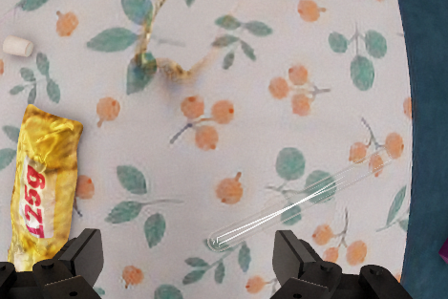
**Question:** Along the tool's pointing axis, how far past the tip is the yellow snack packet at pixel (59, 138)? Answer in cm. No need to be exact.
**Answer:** 11 centimetres

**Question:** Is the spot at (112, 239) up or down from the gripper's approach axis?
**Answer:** Down

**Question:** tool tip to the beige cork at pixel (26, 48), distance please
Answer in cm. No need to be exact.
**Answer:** 24 centimetres

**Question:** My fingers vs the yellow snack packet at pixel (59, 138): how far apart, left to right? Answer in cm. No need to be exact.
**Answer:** 12 centimetres left

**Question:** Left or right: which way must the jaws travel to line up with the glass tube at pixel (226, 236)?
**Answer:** Right

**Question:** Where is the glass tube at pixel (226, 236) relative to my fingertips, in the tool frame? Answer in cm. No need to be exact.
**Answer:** 3 centimetres right, 4 centimetres down, 11 centimetres forward

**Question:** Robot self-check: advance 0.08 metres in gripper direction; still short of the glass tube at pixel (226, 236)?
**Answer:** Yes

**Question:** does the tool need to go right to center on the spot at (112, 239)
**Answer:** No

